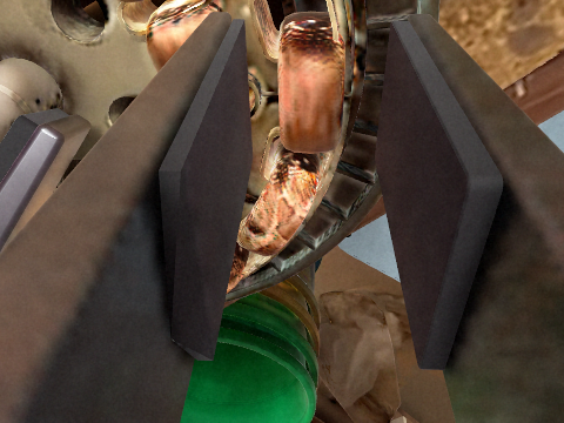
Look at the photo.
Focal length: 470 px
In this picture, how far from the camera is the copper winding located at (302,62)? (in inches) 3.5 inches
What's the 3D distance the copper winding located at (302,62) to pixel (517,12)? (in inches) 3.9 inches
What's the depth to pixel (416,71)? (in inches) 2.4 inches
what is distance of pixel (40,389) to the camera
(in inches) 1.0 inches
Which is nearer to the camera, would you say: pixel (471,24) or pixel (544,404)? Pixel (544,404)
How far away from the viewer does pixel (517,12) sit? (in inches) 5.8 inches
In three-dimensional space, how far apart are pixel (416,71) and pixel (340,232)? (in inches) 3.4 inches
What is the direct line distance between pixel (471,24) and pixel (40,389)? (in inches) 6.4 inches
